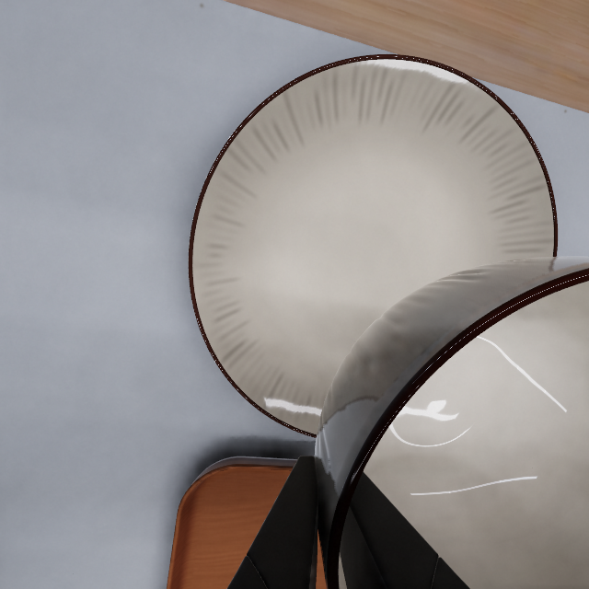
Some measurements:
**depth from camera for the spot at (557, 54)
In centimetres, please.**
19.5

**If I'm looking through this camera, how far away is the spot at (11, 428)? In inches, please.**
6.6

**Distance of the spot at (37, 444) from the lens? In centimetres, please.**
17.2

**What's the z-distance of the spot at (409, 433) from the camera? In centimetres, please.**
12.5

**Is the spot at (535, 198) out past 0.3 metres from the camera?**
No.

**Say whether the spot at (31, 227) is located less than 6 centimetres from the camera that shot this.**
No.

